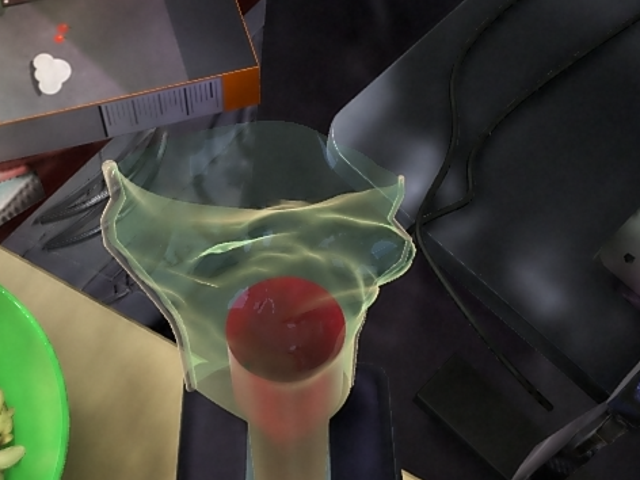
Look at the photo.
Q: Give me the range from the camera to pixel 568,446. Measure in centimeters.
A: Roughly 50.6 centimeters.
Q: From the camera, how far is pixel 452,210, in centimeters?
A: Roughly 52.8 centimeters.
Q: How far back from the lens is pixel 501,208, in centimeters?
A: Roughly 54.0 centimeters.
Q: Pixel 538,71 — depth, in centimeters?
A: Roughly 57.4 centimeters.
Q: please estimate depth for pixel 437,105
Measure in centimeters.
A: Roughly 56.0 centimeters.
